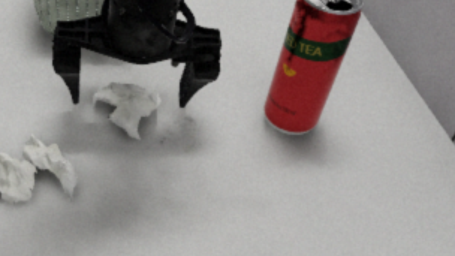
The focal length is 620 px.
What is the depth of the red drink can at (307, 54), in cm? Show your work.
True size ≈ 5.4 cm
Opposite edges: (283, 45), (339, 67)
Size in pixels = √((339 - 283)² + (67 - 45)²) = 60 px
Distance from the camera = focal length · true size / size in pixels = 620 · 5.4 / 60 = 55.8 cm
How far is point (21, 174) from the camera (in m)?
0.531
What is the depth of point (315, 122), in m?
0.612
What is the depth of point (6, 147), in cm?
57.7
